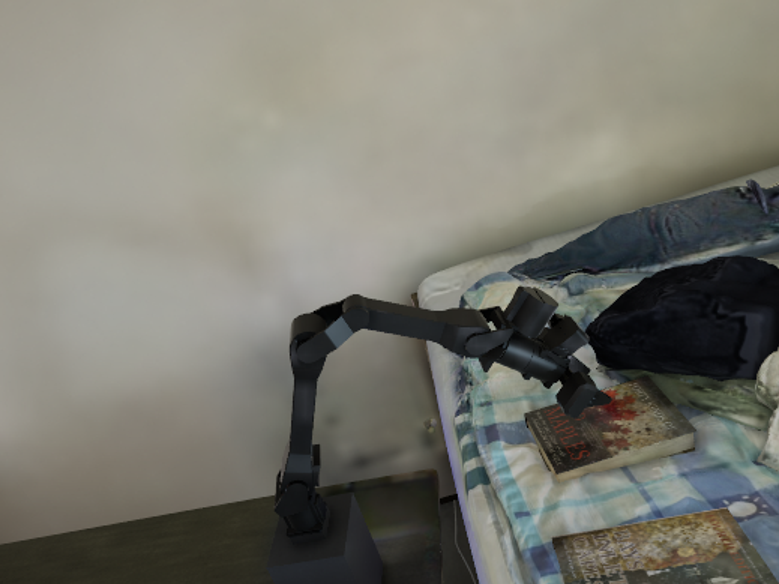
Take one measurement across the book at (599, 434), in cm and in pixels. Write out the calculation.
Physical span ≈ 24.4 cm
Edge pixels: (540, 452), (678, 411)
Span in pixels = √((678 − 540)² + (452 − 411)²) = 144 px
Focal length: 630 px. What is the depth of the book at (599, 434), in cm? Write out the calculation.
Depth = focal length × physical span / span in pixels = 630 × 24.4 / 144 = 106.8 cm
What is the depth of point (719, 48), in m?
1.736
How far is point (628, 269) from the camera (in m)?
1.560
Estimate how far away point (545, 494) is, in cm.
102.3
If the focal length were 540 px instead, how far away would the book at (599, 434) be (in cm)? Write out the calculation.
Depth = focal length × physical span / span in pixels = 540 × 24.4 / 144 = 91.5 cm
